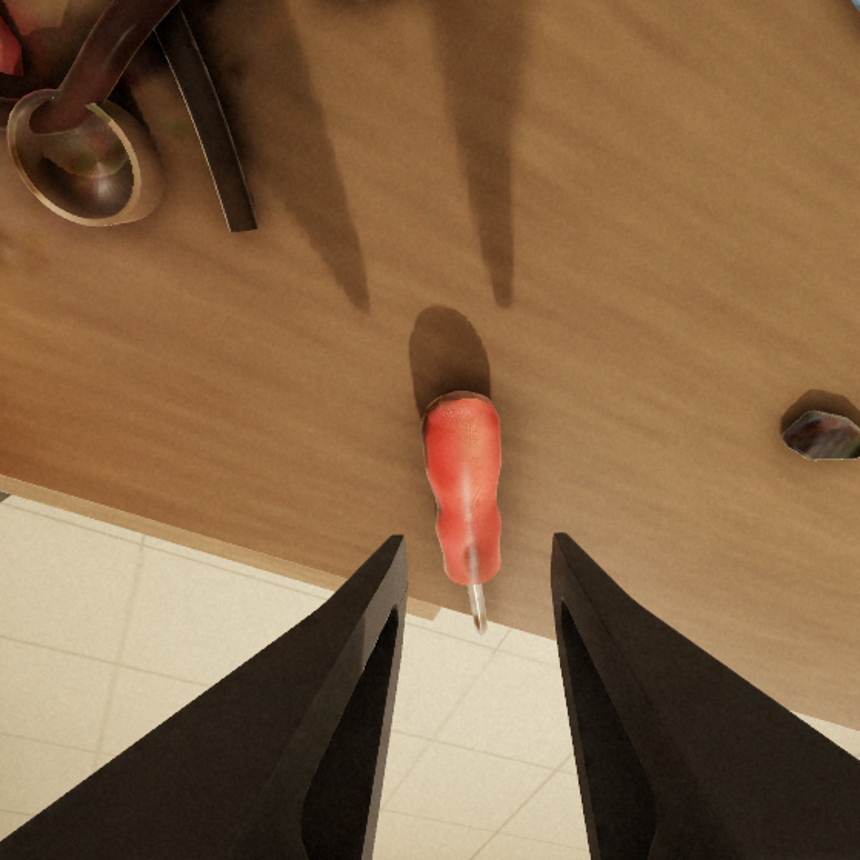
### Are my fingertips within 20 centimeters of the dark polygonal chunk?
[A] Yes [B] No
A

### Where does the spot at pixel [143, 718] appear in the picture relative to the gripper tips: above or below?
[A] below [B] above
A

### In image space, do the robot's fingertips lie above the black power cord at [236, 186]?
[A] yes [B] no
B

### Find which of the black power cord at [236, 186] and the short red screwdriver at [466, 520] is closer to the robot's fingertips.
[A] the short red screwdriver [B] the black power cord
A

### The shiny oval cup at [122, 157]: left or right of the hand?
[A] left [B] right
A

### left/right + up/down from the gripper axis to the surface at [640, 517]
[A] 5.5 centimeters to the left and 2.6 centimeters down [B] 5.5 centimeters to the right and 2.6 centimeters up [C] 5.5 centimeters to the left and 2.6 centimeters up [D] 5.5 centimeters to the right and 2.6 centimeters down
D

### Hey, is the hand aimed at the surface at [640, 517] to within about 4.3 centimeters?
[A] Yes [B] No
B

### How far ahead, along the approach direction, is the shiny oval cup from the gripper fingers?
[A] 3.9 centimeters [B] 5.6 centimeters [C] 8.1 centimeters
A

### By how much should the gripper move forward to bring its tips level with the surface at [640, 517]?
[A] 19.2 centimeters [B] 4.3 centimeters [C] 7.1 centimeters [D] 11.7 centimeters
B

